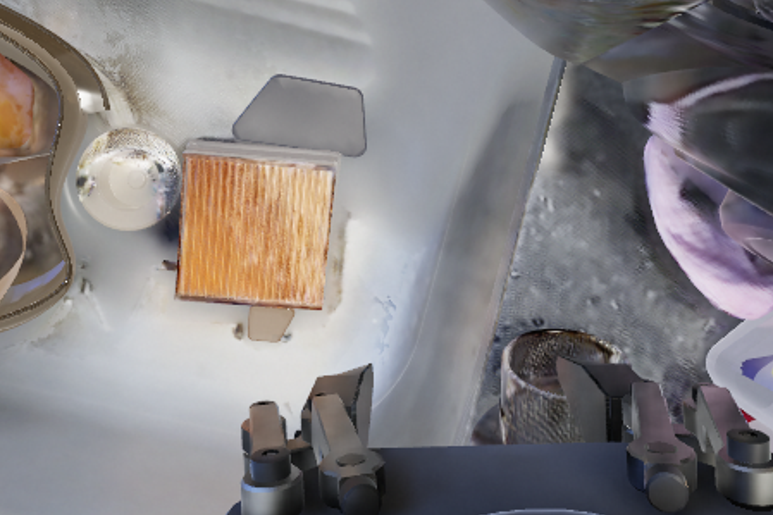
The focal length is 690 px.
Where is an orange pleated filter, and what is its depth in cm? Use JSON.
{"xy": [248, 219], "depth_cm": 47.9}
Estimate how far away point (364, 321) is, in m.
0.543
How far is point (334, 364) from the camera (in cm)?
53.7
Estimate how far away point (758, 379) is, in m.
0.289
